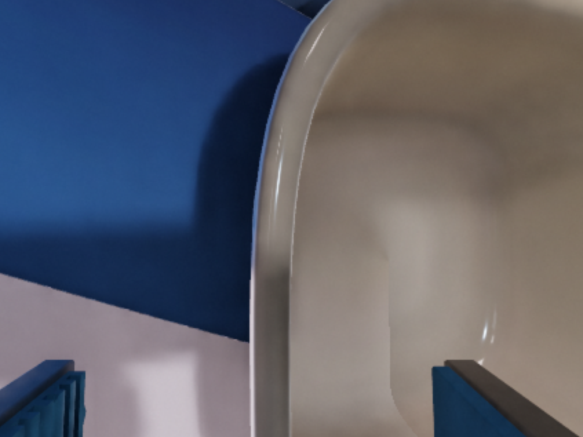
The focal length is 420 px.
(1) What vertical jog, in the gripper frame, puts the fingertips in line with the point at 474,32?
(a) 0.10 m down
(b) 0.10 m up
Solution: (b)
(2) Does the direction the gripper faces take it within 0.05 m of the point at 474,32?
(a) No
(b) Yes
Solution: (a)
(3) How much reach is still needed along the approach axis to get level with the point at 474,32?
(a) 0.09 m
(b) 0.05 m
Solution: (b)
